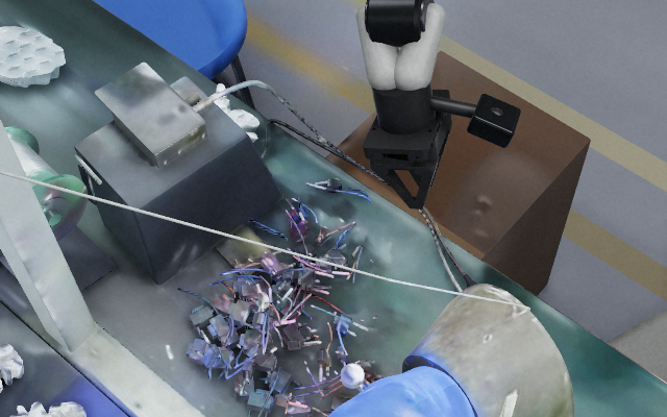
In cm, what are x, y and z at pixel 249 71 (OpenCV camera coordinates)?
(-19.1, -31.2, 230.1)

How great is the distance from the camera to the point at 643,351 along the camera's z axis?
65.50 inches

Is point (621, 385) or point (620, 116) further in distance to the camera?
point (620, 116)

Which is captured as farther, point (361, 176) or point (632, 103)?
point (632, 103)

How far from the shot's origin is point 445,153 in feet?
5.199

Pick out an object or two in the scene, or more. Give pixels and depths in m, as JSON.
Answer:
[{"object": "thin grey cord", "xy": [225, 93], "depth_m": 1.067}, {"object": "wired plug", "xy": [336, 186], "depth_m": 1.183}]

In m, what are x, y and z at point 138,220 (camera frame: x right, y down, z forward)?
(-0.196, 0.012, 1.012)

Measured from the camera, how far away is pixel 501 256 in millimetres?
1556

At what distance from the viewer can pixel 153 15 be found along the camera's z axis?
1.758m

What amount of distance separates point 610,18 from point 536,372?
1743 millimetres

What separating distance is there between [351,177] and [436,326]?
0.387 meters

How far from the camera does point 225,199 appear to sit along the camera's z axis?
109.7cm

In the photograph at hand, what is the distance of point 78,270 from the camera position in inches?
44.34

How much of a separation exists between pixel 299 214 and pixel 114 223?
8.11 inches

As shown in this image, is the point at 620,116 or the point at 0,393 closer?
the point at 0,393

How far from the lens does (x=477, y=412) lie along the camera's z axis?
0.782 metres

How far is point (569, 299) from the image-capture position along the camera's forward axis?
76.79 inches

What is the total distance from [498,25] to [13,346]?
158.4cm
